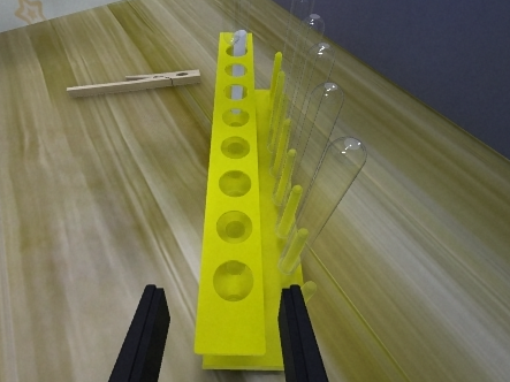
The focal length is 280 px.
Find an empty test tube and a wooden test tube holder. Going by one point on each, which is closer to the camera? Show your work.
Empty test tube: at (298, 178), depth ≈ 16.9 cm
Wooden test tube holder: at (190, 76), depth ≈ 37.8 cm
Compare the depths: 16.9 < 37.8
Closer to the camera: empty test tube
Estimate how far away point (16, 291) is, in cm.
23.0
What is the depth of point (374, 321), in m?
0.218
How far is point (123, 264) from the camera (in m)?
0.244
